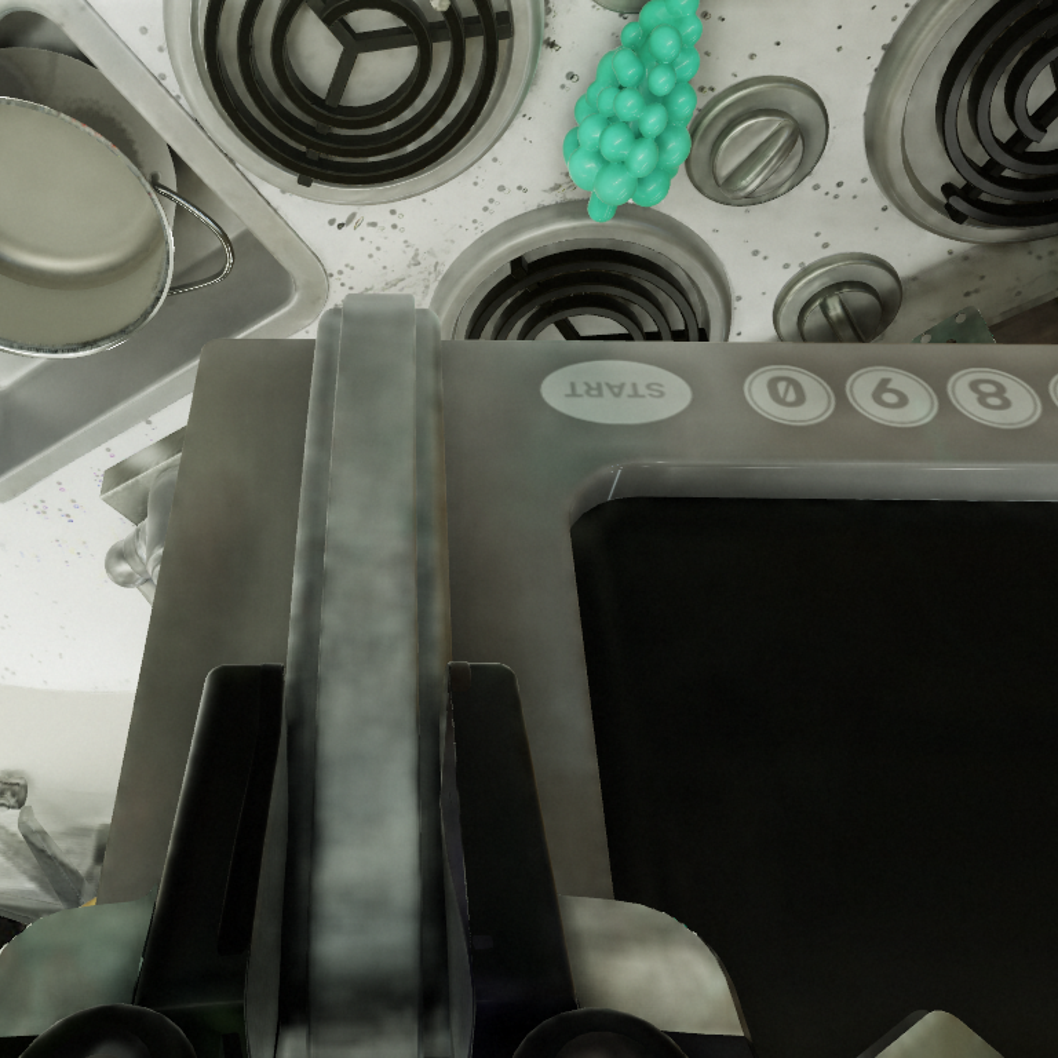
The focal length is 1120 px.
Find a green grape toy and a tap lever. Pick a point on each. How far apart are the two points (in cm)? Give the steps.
Green grape toy: at (638, 121), depth ~ 39.1 cm
Tap lever: at (130, 565), depth ~ 55.5 cm
Gap across the image ~ 26.8 cm
Depth gap = 55.5 - 39.1 = 16.4 cm
Total distance = sqrt(gap across the image**2 + depth gap**2) = sqrt(26.8**2 + 16.4**2) = 31.4 cm
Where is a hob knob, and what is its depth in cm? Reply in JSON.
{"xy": [745, 159], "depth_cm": 42.7}
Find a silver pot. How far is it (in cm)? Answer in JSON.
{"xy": [64, 161], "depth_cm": 51.6}
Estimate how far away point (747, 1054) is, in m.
0.073
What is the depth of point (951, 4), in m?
0.385
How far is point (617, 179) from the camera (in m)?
0.401
